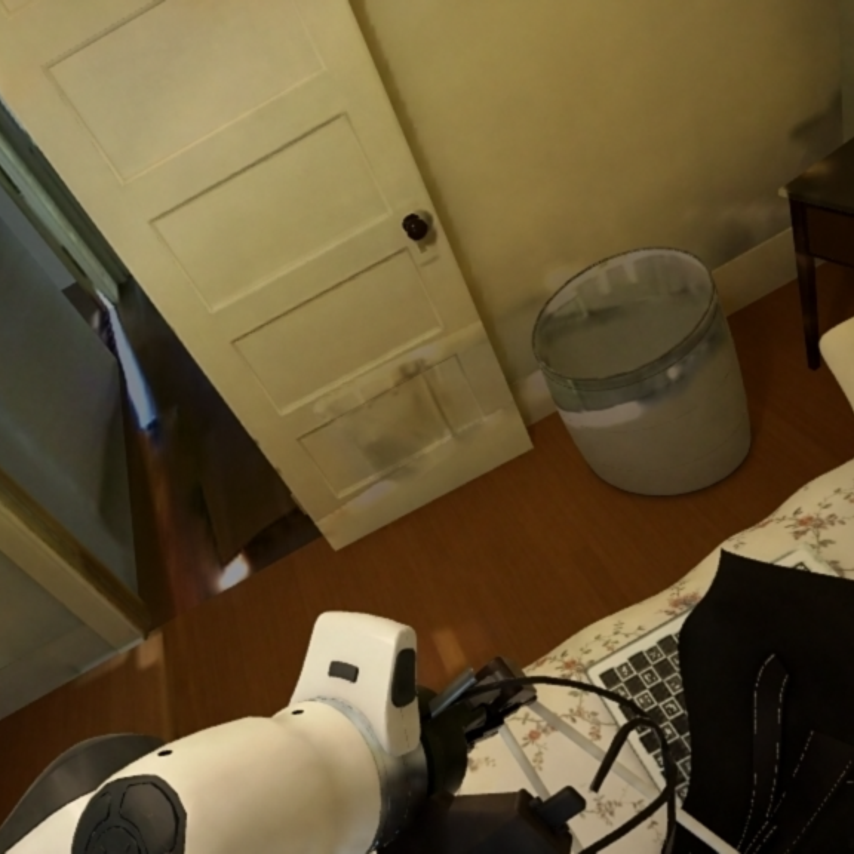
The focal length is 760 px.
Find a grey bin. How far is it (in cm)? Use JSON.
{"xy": [666, 402], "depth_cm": 174.0}
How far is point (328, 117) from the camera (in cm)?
166.6
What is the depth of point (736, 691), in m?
0.718
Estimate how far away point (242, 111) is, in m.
1.626
